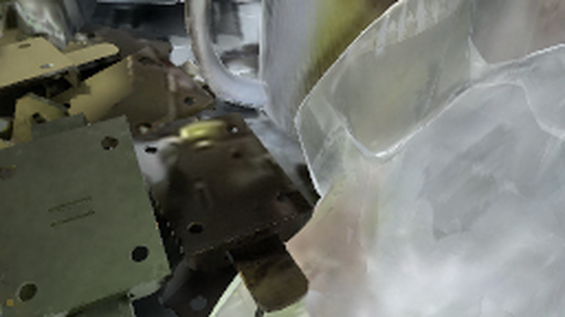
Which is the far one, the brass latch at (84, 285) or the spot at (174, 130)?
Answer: the spot at (174, 130)
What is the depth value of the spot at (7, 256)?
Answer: around 11.6 centimeters
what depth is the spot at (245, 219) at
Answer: around 12.9 centimeters
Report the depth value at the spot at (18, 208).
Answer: around 12.3 centimeters
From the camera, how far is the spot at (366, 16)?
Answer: around 15.5 centimeters
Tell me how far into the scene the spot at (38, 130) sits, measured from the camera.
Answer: around 14.0 centimeters
